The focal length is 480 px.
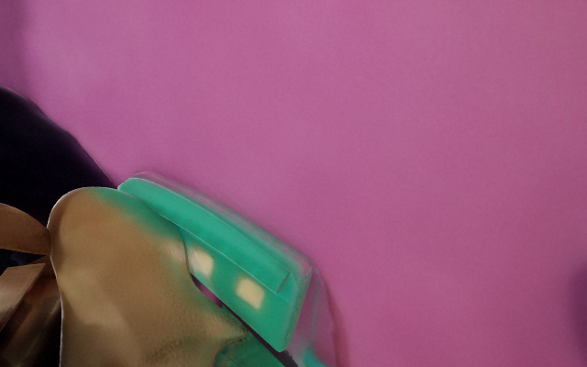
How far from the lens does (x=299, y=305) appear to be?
39.8 centimetres

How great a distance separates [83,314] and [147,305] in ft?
0.15

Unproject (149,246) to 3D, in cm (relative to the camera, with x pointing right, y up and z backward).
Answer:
(-11.9, -5.2, -39.6)

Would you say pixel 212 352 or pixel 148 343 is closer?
pixel 148 343

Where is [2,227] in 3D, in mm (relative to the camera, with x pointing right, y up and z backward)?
(-218, -33, -357)

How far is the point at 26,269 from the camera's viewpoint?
15.87 inches

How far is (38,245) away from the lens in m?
0.37

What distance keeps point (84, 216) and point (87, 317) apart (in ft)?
0.26

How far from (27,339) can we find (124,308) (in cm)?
10.4

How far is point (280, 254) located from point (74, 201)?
0.17 meters

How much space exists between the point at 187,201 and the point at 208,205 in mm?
19

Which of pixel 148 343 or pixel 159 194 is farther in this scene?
pixel 159 194

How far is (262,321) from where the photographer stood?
0.41 metres

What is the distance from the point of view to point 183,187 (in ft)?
1.43

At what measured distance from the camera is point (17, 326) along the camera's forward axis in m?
0.41

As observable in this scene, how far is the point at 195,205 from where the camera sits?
0.41 metres

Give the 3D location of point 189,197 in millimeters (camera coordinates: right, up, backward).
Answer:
(-92, -13, -423)

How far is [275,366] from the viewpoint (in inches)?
16.61

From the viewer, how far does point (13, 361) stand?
1.283ft

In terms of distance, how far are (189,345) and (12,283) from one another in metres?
0.15
